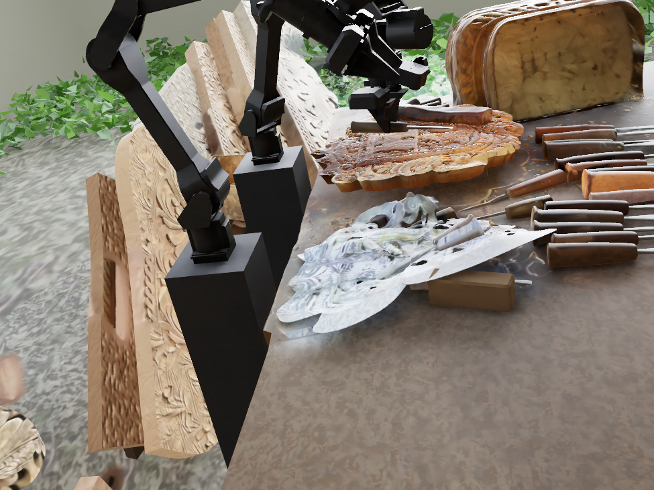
What's the distance from my viewpoint to the brown handled chisel at pixel 559,175? (in meters) Use a full sentence. -> The brown handled chisel at pixel 559,175 has a depth from the camera of 1.17 m.
Say the depth of the carved wooden block at pixel 238,108. (in meters) Use a full sentence. -> The distance from the camera to the carved wooden block at pixel 238,108 is 3.19 m.
So how far away from us is pixel 300,97 in this picture? (in meters) Use a full sentence. -> Seen from the camera, pixel 300,97 lies at a depth of 3.19 m.
Compared with pixel 553,249, is the crumpled silvery sheets at pixel 408,208 closer to the camera? Answer yes or no. -> no
How far is the brown handled chisel at pixel 559,175 located from the crumpled silvery sheets at pixel 408,208? (in meters) Use a full sentence. -> From the brown handled chisel at pixel 559,175 to the crumpled silvery sheets at pixel 408,208 it is 0.29 m.
